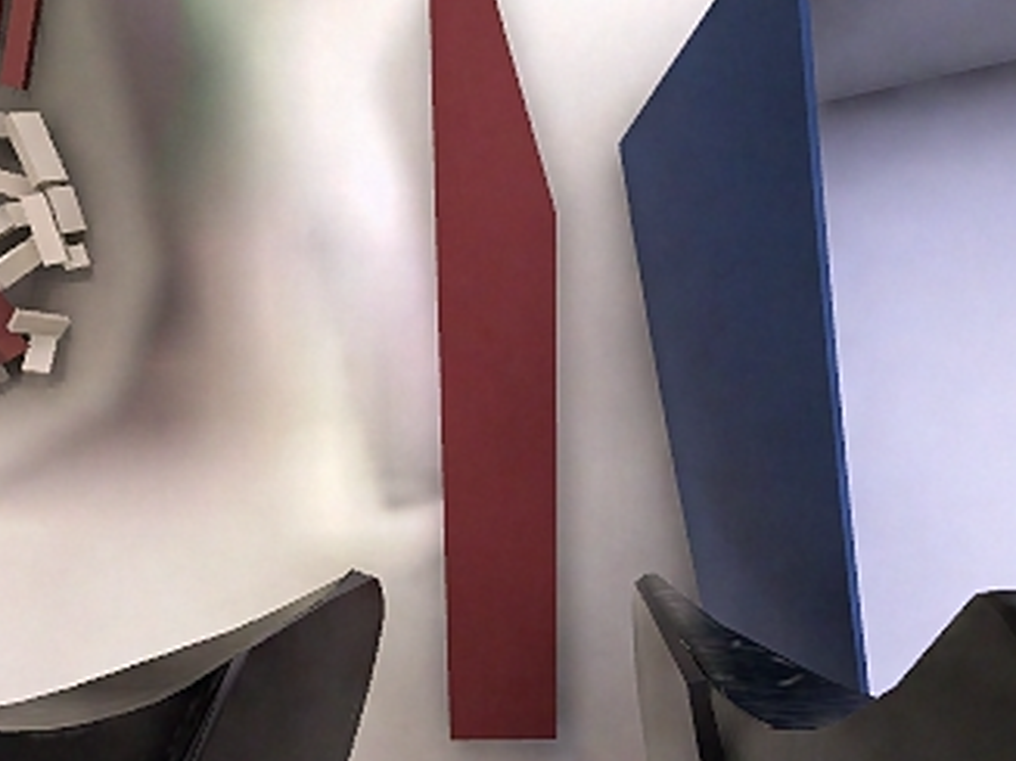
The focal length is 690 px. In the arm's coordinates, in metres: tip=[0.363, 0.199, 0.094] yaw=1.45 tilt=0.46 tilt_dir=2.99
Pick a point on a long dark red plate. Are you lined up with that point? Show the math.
Long dark red plate: at (470, 63)
Spot straight below the gripper: (513, 494)
Offset right in the picture ≈ -0.008 m
Offset up in the picture ≈ 0.102 m
Picture right, in the arm's axes = (cos(yaw), sin(yaw)) = (cos(1.45), sin(1.45)) = (0.121, 0.993)
Picture up, in the arm's axes = (-sin(yaw), cos(yaw)) = (-0.993, 0.121)
Move = offset right * picture right + offset up * picture up = -0.008 * (0.121, 0.993) + 0.102 * (-0.993, 0.121) = (-0.102, 0.004) m
New position = tip + move = (0.363, 0.199) + (-0.102, 0.004) = (0.261, 0.203) m
Length of the move = sqrt((-0.102)^2 + 0.004^2) = 0.102 m
Lined up (within 0.02 m)? 0.102 >= 0.02, so no
